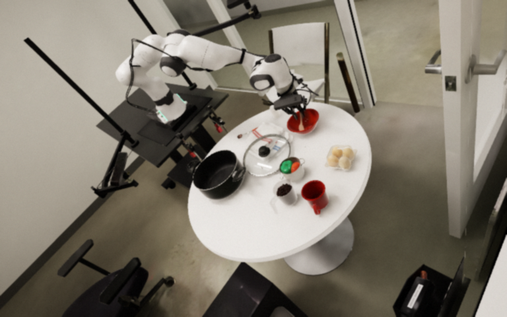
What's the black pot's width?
About 0.25 m.
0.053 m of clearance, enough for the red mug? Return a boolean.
False
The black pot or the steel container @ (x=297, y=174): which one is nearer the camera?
The steel container.
